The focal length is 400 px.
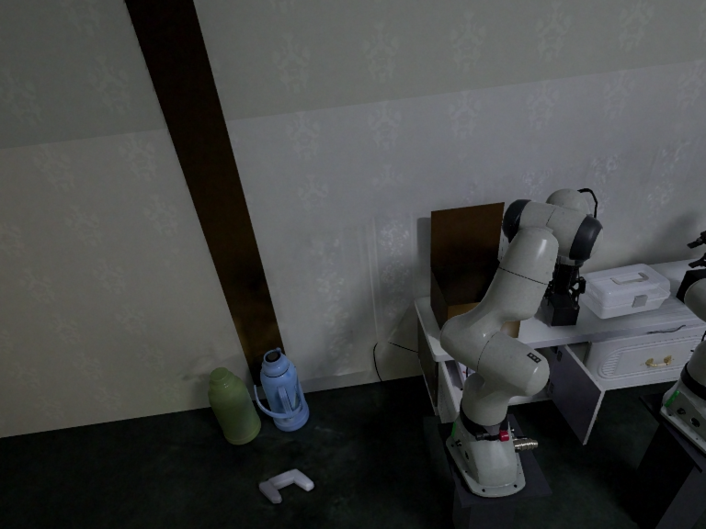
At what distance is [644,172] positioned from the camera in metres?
1.528

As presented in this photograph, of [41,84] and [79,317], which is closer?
[41,84]

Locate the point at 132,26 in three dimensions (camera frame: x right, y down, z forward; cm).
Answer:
(-60.2, -65.3, 110.4)

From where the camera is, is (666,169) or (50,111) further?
(666,169)

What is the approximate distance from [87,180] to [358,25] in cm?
98.1

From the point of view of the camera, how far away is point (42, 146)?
1.244 metres

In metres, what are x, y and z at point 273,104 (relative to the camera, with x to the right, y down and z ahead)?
(-0.246, -0.496, 1.247)

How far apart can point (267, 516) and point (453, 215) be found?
128.4 cm

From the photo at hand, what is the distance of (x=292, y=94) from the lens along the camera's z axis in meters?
1.238

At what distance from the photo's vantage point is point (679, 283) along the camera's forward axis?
1.621 meters

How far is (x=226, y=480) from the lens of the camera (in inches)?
63.16

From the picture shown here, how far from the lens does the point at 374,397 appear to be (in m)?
1.873

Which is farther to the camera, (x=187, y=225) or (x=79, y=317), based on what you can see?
(x=79, y=317)

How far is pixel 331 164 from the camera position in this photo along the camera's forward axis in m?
1.367

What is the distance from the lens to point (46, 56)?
1.122 metres

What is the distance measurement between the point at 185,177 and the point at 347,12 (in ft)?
2.336

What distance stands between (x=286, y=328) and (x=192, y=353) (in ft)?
1.383
